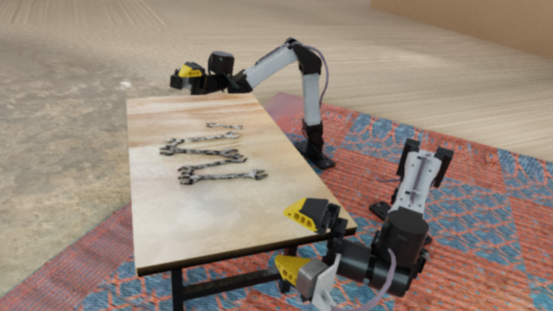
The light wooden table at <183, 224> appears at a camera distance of 60 cm.
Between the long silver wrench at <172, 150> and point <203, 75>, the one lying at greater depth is point <203, 75>.
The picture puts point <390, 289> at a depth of 53 cm.
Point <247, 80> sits 119 cm from the camera.
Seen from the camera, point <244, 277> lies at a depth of 79 cm.
